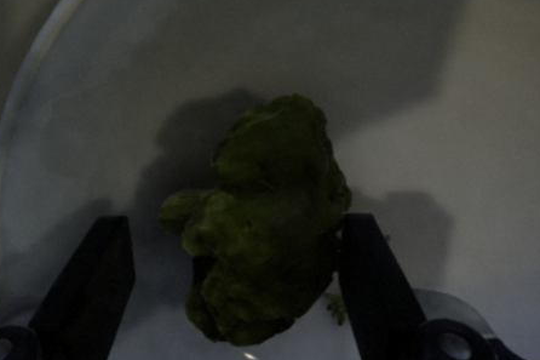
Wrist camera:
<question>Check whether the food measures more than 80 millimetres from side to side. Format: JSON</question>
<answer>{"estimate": false}</answer>
